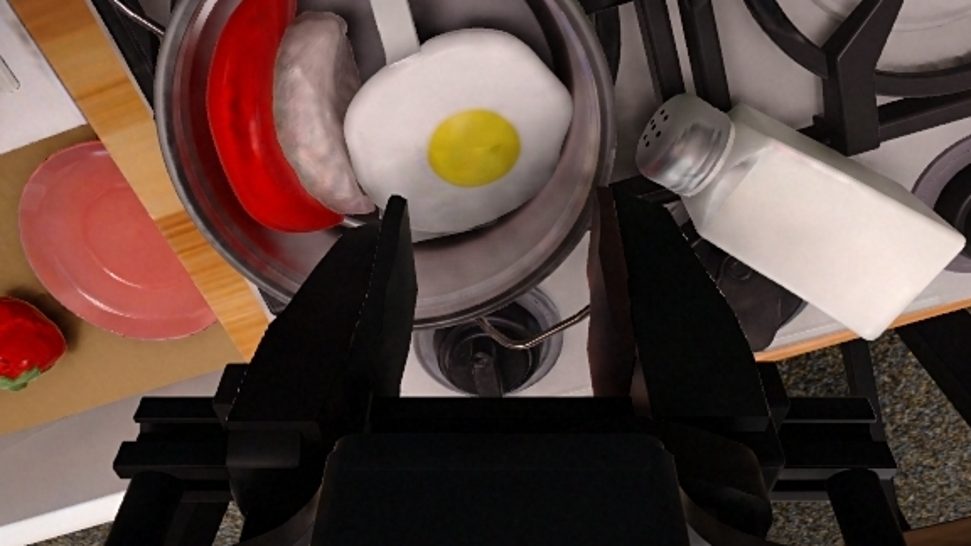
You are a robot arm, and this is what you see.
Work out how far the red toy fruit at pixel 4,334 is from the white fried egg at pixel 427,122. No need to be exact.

Approximately 27 cm

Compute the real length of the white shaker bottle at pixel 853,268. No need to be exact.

Approximately 6 cm

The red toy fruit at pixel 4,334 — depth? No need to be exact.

Approximately 31 cm

